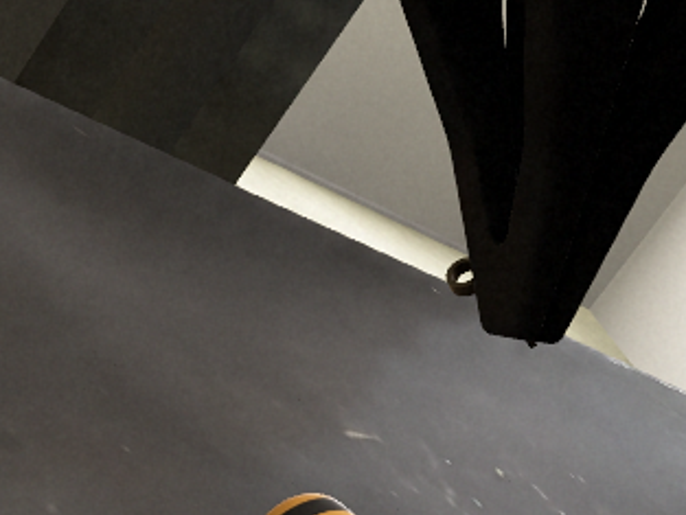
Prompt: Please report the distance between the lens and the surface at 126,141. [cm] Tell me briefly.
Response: It's roughly 75.9 cm from the lens.

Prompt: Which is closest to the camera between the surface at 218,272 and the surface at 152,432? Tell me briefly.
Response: Looks like the surface at 152,432.

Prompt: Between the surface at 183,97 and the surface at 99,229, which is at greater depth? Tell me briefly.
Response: The surface at 183,97 sits farther back.

